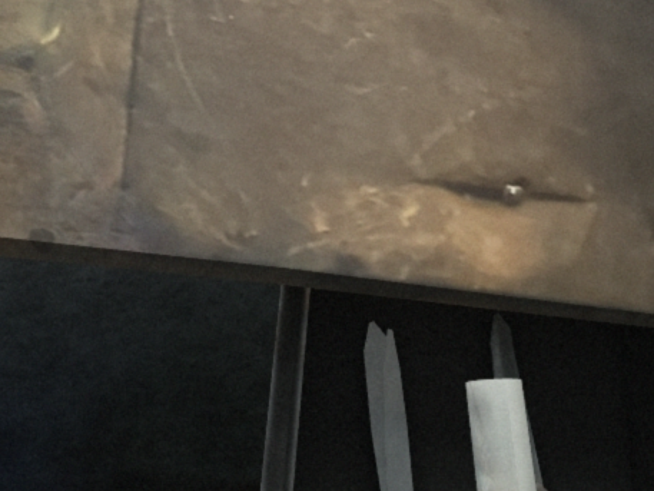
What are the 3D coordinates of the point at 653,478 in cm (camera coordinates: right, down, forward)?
(24.8, 17.7, 42.3)

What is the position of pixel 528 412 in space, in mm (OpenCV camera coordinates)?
(154, 127, 430)

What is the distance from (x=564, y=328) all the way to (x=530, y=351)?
39 mm

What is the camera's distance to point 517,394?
7.14 inches

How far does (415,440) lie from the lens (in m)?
0.403

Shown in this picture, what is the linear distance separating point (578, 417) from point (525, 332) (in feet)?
0.251

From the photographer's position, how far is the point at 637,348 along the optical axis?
455 mm

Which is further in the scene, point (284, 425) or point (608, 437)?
point (608, 437)

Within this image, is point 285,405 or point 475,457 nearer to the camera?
point 475,457

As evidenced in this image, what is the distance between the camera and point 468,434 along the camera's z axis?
0.414 m

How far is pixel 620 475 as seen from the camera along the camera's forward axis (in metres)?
0.435

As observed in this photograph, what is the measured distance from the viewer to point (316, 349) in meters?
0.403

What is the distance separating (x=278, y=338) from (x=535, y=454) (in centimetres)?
22.1

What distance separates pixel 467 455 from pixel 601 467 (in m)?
0.116

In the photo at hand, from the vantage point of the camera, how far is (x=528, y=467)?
176 mm

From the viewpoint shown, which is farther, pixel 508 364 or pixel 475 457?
pixel 508 364

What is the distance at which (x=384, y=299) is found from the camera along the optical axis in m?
0.426

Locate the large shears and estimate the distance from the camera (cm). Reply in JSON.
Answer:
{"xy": [385, 361], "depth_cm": 40.0}
